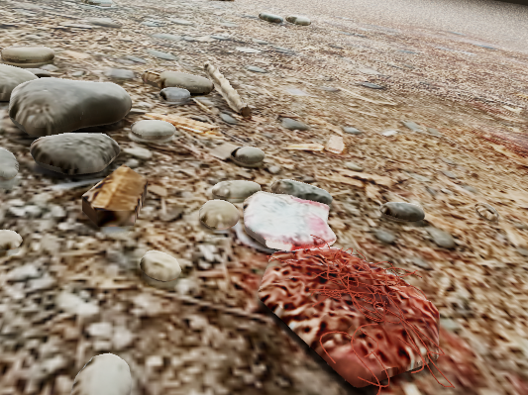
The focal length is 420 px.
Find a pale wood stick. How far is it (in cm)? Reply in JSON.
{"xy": [226, 89], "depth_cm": 60.0}
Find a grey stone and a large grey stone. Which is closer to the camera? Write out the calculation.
Grey stone: at (49, 153), depth: about 34.6 cm
Large grey stone: at (44, 95), depth: about 39.4 cm
Comparison: 34.6 < 39.4
Closer to the camera: grey stone
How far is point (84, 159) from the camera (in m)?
0.349
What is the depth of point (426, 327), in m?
0.246
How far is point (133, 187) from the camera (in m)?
0.332
